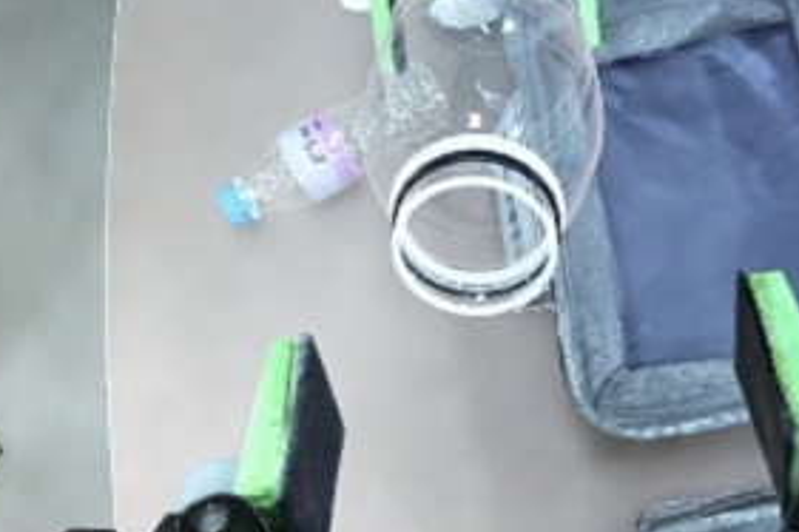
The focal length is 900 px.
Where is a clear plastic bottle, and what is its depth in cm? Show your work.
Location: (464, 21)
Opposite edges: (364, 105), (602, 105)
Apparent span = 602 - 364 = 238 px
Actual span ≈ 6.7 cm
Depth = focal length * actual span / apparent span = 900 * 6.7 / 238 = 25.3 cm
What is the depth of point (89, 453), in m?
1.42
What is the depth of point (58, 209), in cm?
156.8
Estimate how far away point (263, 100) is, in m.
0.65
